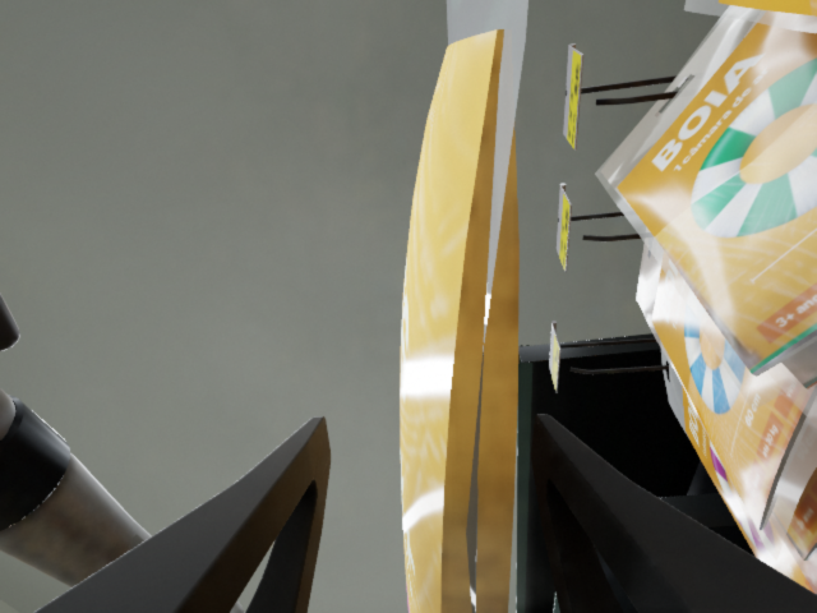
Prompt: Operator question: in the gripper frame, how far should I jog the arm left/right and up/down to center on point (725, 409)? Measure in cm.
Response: 21.0 cm to the right, 13.3 cm down.

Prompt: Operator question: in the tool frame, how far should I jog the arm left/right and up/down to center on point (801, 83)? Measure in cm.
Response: 21.0 cm to the right, 6.9 cm up.

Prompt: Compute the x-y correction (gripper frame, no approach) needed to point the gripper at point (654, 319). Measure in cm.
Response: 23.7 cm to the right, 15.6 cm down.

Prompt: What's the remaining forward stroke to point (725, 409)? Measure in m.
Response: 0.173 m.

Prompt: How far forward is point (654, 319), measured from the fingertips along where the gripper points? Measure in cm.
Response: 34.0 cm.

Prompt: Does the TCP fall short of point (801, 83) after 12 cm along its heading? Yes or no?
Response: Yes.

